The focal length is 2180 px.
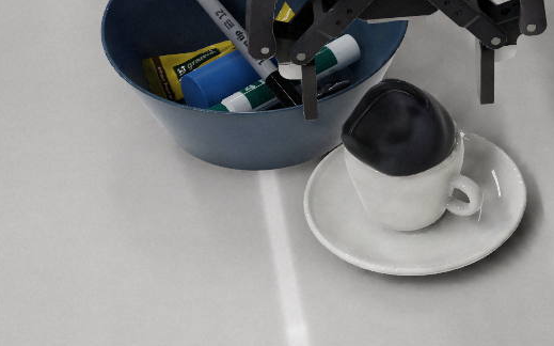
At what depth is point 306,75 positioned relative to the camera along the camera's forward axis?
1.122 m

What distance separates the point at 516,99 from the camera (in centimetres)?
127.8

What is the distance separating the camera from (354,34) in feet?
4.267

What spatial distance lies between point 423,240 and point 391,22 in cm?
14.9

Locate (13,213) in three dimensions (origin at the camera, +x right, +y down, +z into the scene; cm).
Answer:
(-14.9, 2.3, 123.4)

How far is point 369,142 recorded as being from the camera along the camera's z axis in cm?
114.2

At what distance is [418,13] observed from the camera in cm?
110.0

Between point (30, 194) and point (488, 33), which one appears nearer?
point (488, 33)

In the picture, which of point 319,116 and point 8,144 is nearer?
point 319,116

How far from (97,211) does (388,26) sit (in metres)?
0.201

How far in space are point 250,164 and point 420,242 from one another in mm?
117

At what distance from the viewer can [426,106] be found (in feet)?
3.742

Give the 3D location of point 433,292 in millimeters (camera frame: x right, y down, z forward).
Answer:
(84, 63, 1160)

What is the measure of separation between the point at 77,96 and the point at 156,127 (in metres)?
0.059

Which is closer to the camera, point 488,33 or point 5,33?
point 488,33

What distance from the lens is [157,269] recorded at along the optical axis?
118.9 cm

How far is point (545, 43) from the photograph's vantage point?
4.320 ft
